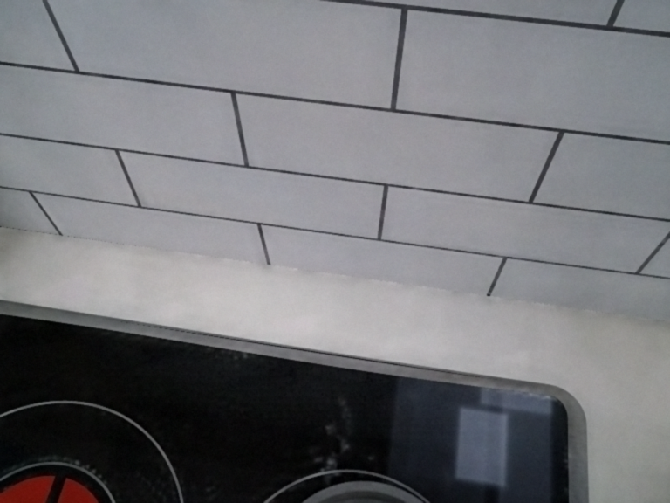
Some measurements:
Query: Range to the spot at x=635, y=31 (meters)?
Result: 0.154
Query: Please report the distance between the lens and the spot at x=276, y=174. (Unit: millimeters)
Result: 230
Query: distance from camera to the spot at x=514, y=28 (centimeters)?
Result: 16.0
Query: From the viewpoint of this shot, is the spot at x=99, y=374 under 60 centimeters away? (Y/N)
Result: Y.
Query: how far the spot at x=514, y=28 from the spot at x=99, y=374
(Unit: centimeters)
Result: 20.4
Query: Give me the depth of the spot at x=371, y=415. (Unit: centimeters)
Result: 25.3
